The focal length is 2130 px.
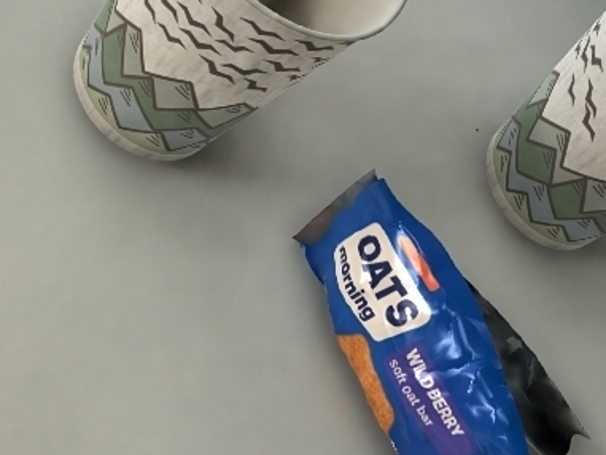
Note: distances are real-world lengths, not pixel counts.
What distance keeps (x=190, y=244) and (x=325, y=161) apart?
0.253 feet

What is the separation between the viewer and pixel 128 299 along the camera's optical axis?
0.74 metres

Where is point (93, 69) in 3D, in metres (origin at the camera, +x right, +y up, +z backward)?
(-0.074, 0.056, -0.756)

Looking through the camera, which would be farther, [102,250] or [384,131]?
[384,131]

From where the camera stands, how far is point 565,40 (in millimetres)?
918

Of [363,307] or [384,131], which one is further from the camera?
[384,131]

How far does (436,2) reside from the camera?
88.7 centimetres

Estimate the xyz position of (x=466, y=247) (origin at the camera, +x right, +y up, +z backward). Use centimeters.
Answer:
(6.4, -0.8, -83.4)

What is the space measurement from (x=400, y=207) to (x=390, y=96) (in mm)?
97

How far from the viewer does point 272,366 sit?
76.1 cm

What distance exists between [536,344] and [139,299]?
0.17 m

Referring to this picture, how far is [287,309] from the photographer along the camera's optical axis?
775mm

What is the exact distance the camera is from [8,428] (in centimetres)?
69.6

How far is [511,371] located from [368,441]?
6.2 cm

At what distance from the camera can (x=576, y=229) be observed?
2.755ft

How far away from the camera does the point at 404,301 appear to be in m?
0.76

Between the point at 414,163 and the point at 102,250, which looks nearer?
the point at 102,250
